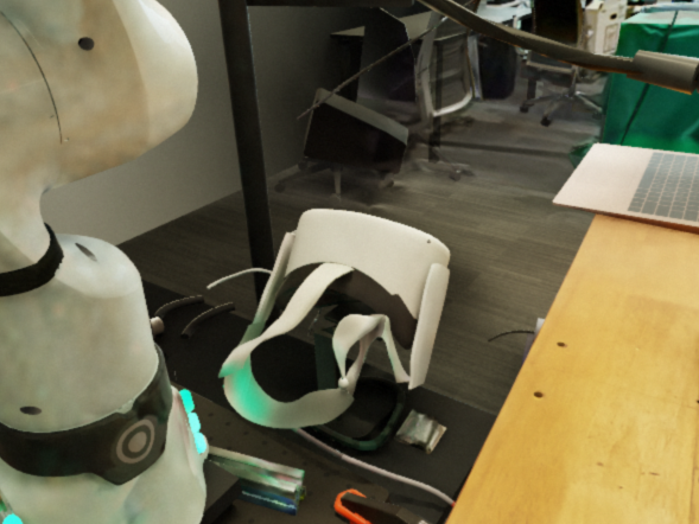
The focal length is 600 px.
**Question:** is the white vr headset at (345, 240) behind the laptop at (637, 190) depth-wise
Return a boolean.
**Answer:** False

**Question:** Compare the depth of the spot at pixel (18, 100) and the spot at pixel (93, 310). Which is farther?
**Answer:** That's the spot at pixel (93, 310).

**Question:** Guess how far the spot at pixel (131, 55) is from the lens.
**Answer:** The camera is 32.5 cm from the spot at pixel (131, 55).

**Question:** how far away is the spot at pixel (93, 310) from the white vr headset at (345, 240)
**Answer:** Approximately 27.7 cm.

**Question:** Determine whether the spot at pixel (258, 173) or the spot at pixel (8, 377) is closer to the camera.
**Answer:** Should be the spot at pixel (8, 377).

